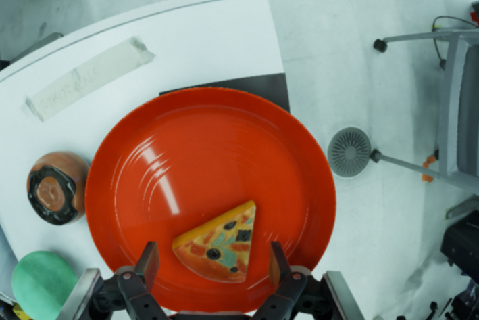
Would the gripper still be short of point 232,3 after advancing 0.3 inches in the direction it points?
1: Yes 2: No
1
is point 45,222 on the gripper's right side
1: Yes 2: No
2
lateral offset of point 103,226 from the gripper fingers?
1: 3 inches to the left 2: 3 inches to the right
1
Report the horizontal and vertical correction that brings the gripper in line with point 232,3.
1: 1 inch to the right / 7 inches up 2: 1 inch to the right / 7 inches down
1
